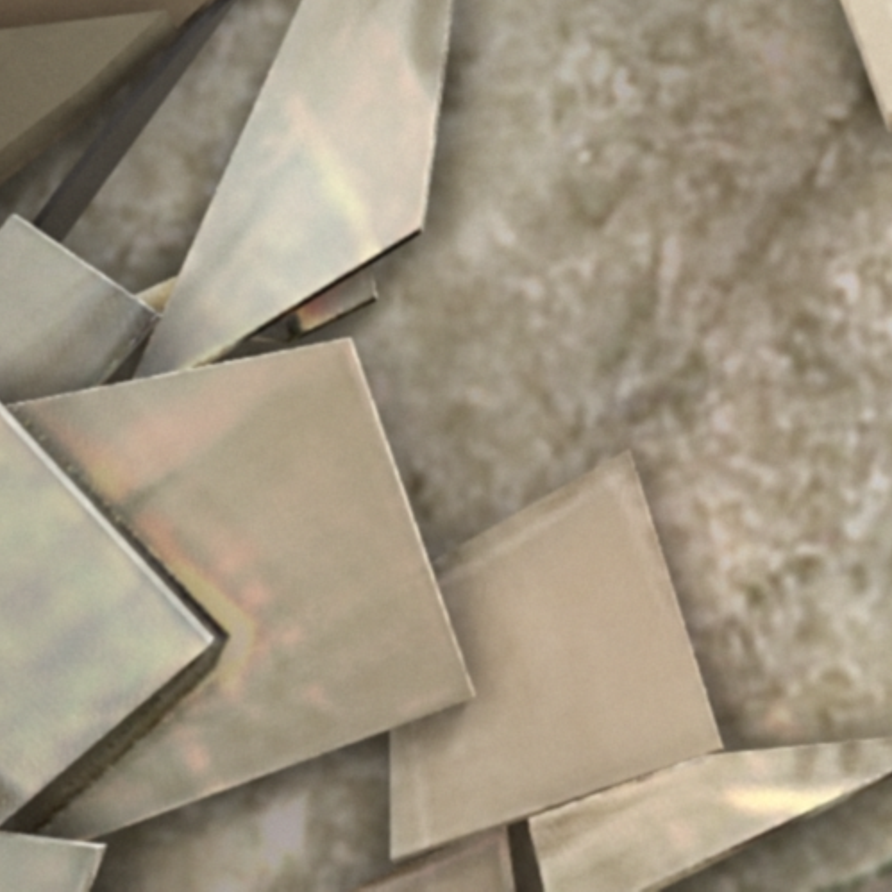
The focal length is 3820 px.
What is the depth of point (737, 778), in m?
0.806
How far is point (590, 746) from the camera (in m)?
0.812
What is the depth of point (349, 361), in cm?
81.4
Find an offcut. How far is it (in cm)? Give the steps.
Position in the image: (338, 124)
Edge pixels: (241, 135), (425, 218)
Apparent size = √((425 - 241)² + (218 - 135)²) = 202 px
Physical size ≈ 4.6 cm
Distance = focal length × physical size / apparent size = 3820 × 4.6 / 202 = 87.0 cm
